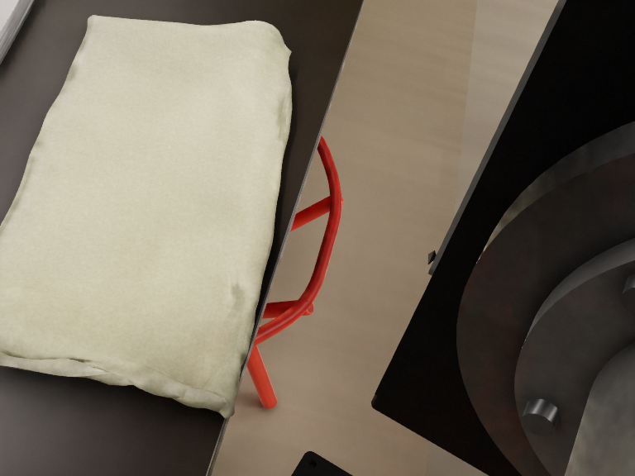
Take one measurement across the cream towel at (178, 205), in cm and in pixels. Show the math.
Real span ≈ 17.6 cm
Edges: (24, 171), (274, 226)
Span in the image = √((274 − 24)² + (226 − 171)²) = 256 px
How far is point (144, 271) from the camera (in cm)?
47.2
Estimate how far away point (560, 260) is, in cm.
16.7
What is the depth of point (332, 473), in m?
1.153
